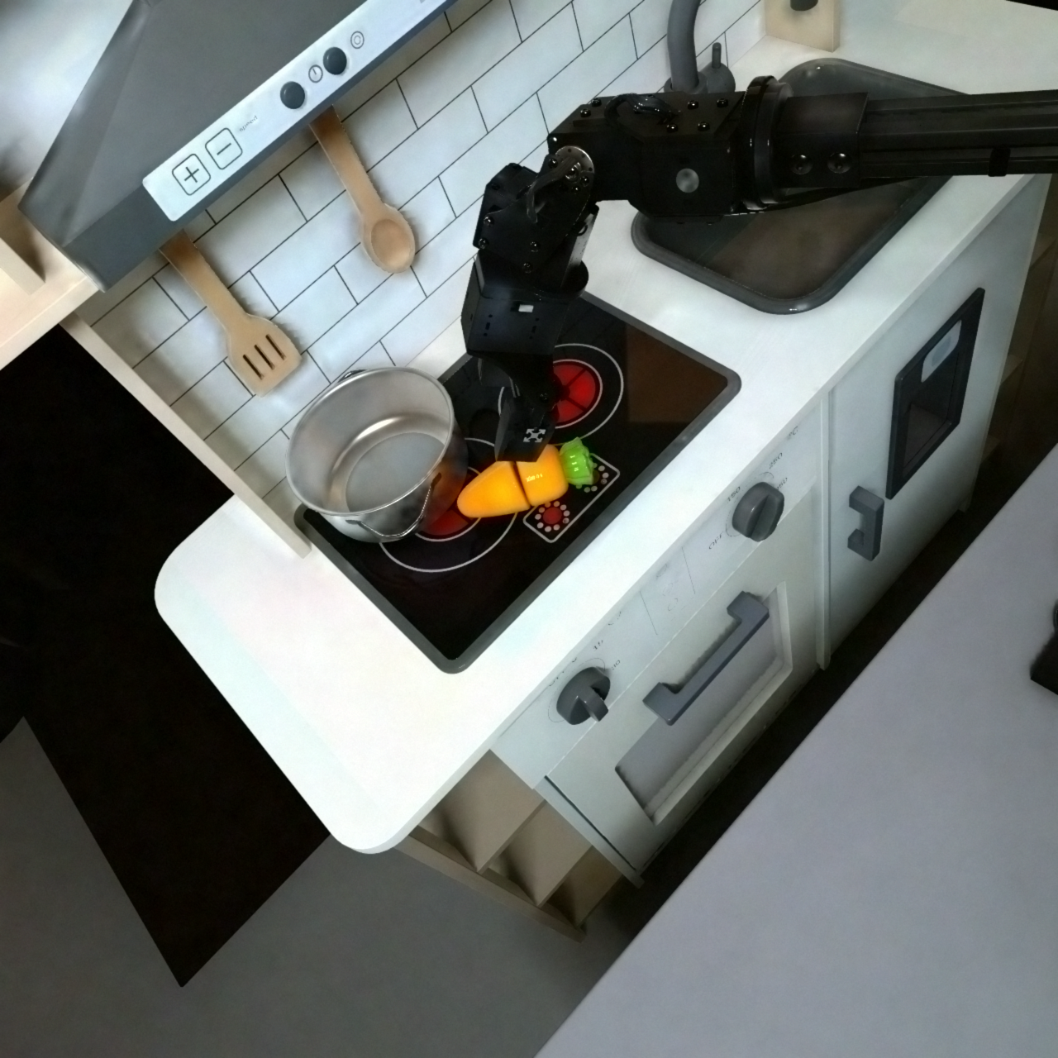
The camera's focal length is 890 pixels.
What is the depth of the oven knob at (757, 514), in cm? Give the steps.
Actual span: about 3.9 cm
Edge pixels: (744, 536), (774, 487)
Apparent span = sqrt((774 - 744)^2 + (536 - 487)^2) = 57 px
Depth = focal length * actual span / apparent span = 890 * 3.9 / 57 = 60.9 cm
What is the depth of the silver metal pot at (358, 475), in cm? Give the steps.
Actual span: about 11.8 cm
Edge pixels: (329, 522), (437, 380)
Apparent span = sqrt((437 - 329)^2 + (522 - 380)^2) = 178 px
Depth = focal length * actual span / apparent span = 890 * 11.8 / 178 = 59.0 cm
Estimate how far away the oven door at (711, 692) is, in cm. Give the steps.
Actual span: about 29.5 cm
Edge pixels: (591, 823), (814, 581)
Apparent span = sqrt((814 - 591)^2 + (823 - 581)^2) = 329 px
Depth = focal length * actual span / apparent span = 890 * 29.5 / 329 = 79.8 cm
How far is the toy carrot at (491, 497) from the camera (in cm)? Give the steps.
Actual span: about 3.0 cm
Edge pixels: (485, 469), (496, 515)
Apparent span = sqrt((496 - 485)^2 + (515 - 469)^2) = 47 px
Depth = focal length * actual span / apparent span = 890 * 3.0 / 47 = 56.8 cm
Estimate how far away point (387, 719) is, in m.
0.54
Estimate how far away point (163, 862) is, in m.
1.15
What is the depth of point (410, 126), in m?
0.58
